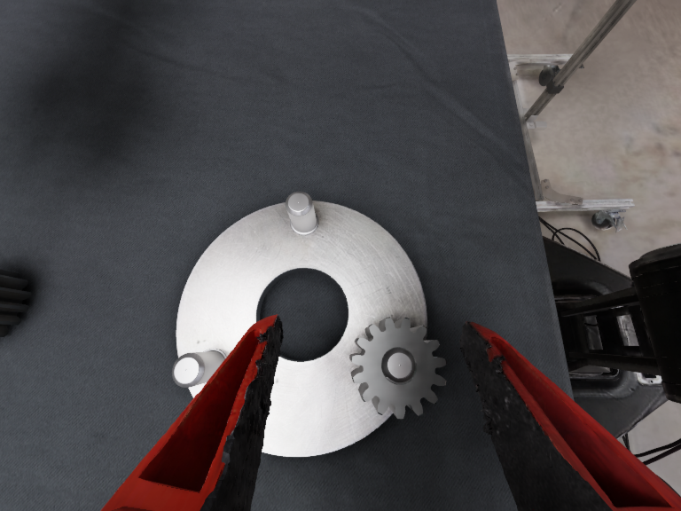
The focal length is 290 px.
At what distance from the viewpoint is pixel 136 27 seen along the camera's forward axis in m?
0.23

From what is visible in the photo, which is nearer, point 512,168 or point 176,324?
point 176,324

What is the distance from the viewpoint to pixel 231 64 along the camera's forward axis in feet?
0.73

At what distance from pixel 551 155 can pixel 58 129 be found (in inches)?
61.40

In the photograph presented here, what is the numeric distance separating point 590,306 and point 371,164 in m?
0.57

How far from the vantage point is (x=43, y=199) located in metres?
0.19

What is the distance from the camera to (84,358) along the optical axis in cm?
16.0

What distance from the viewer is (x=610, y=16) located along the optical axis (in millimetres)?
779

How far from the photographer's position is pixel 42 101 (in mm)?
213

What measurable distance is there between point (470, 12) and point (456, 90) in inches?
3.32

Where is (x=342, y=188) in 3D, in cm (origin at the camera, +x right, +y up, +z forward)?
(0.2, 4.4, 19.0)

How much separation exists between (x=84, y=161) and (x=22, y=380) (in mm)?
137

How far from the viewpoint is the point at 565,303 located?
2.025ft

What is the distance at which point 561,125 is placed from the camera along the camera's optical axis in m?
1.29

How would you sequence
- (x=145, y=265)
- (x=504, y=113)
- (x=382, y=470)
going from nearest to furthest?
(x=382, y=470) < (x=145, y=265) < (x=504, y=113)

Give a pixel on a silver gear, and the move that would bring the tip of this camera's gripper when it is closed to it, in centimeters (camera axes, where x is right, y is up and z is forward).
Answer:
[423, 357], offset (2.5, -1.7, 2.5)

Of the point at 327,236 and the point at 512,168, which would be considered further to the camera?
the point at 512,168

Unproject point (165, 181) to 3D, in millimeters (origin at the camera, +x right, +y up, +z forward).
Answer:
(-116, 49, 193)
